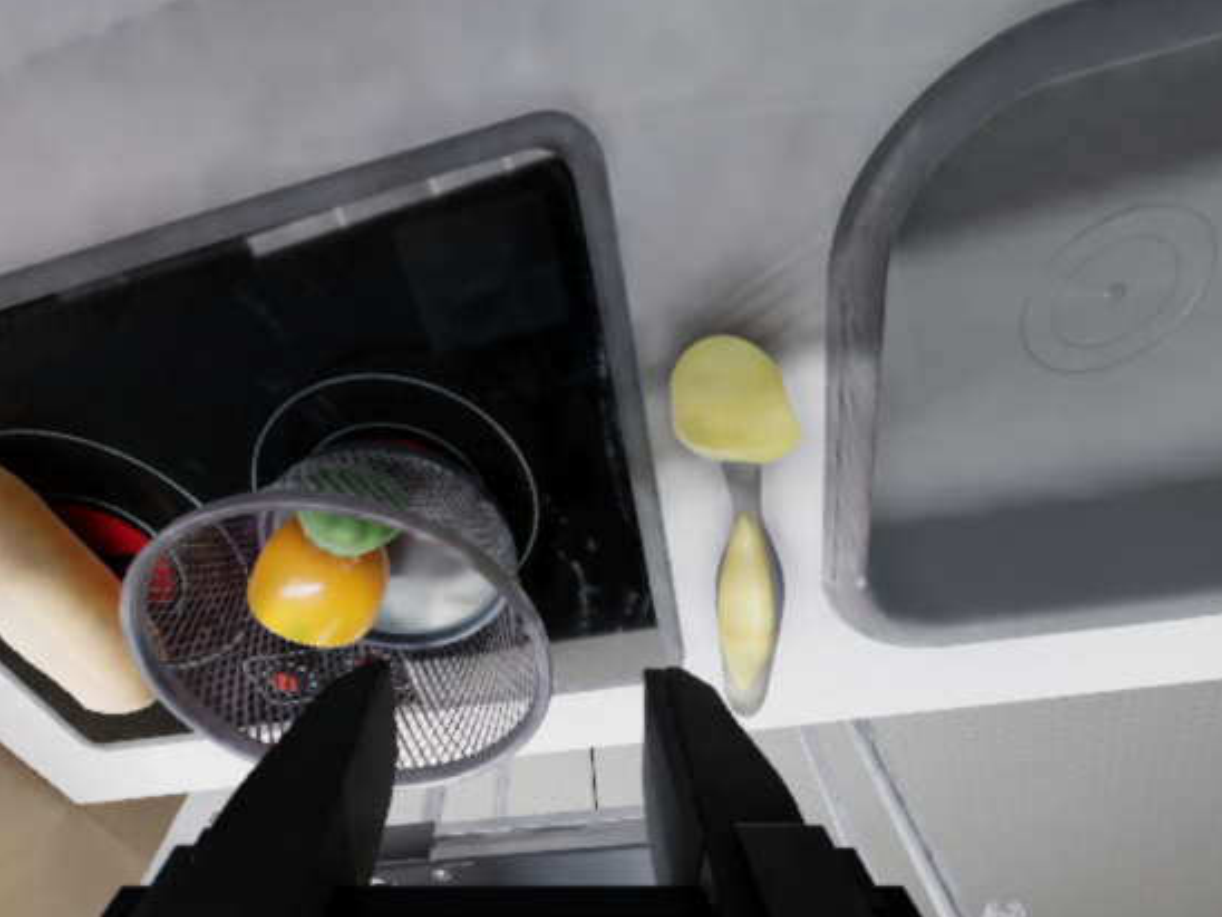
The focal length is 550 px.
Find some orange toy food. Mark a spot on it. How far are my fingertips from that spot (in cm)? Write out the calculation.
Where the fingertips would meet: pixel (517, 706), depth ≈ 10.8 cm
Orange toy food: pixel (311, 576), depth ≈ 14.7 cm
Forward = object depth - fingertip depth = 14.7 - 10.8 = 3.9 cm
Right of the fingertips ≈ -5.6 cm
Down from the fingertips ≈ -1.8 cm
Distance = sqrt(forward^2 + right^2 + down^2) = sqrt(3.9^2 + (-5.6)^2 + (-1.8)^2) = 7.1 cm
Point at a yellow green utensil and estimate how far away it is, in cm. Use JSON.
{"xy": [736, 400], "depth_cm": 13.4}
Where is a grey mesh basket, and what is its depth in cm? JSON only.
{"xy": [453, 543], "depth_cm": 11.8}
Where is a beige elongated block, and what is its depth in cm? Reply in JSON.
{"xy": [85, 652], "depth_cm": 17.4}
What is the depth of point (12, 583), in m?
0.160
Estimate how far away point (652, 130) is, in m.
0.124
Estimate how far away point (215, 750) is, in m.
0.261
